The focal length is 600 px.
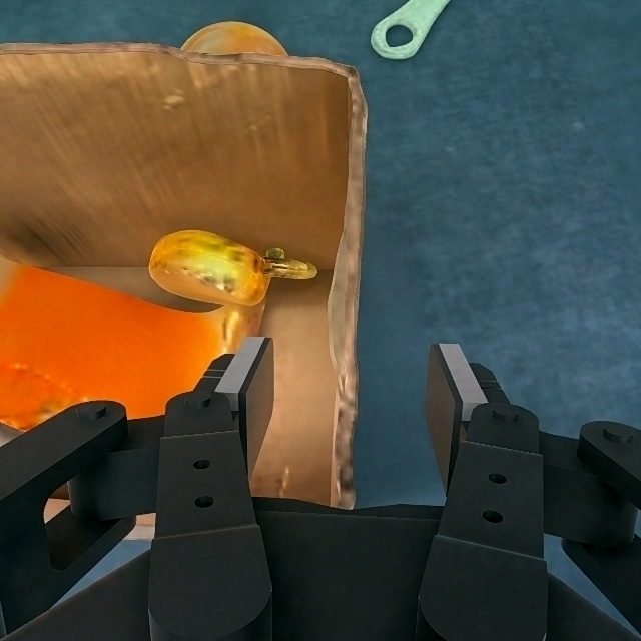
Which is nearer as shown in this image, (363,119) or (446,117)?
(363,119)

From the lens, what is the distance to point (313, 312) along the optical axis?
31.5 centimetres

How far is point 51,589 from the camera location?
9.6 centimetres

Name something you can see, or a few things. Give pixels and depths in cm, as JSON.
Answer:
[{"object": "light green brush", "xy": [417, 20], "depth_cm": 36.9}]

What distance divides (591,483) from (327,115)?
14.3cm

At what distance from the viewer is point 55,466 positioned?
94 mm

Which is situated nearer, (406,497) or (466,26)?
(406,497)

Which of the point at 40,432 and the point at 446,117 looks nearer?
the point at 40,432

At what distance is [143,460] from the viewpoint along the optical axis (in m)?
0.109

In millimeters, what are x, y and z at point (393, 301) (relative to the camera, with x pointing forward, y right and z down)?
(321, 39, -10)

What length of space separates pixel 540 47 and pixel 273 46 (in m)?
0.168

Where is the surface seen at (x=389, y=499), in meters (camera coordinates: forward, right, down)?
(0.292, 0.034, 0.087)

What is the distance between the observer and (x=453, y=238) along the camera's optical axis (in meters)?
0.330

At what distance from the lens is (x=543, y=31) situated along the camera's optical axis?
0.367 m

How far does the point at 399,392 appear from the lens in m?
0.307

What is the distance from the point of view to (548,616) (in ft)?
0.221

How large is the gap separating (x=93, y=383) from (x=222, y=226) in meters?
0.089

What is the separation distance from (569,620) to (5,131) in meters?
0.226
